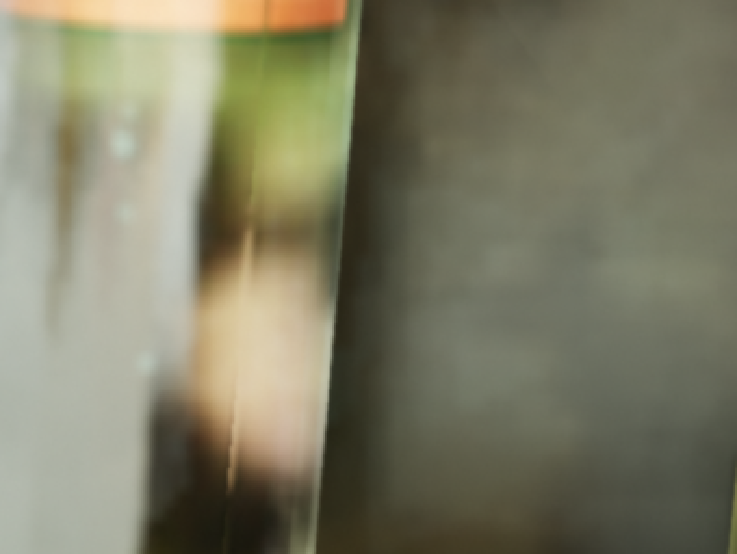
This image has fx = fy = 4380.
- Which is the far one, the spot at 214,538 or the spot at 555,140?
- the spot at 555,140
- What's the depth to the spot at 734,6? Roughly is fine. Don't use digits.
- fifty-seven centimetres
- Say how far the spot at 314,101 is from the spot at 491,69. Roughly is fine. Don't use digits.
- eight centimetres
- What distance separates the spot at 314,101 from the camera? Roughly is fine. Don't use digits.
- forty-nine centimetres
